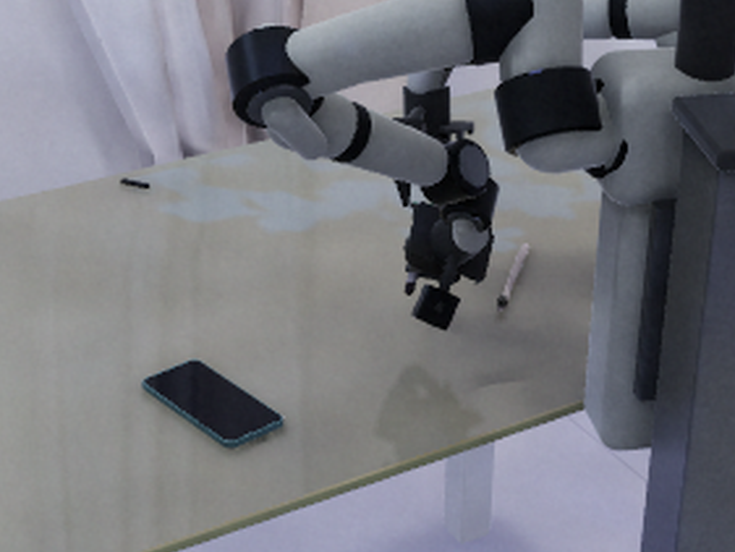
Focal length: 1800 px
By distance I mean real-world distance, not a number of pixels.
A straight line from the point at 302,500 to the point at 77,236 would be 0.7 m long.
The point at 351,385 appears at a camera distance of 2.1 m.
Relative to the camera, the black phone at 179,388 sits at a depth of 2.0 m.
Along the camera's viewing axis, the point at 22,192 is 3.4 m out.
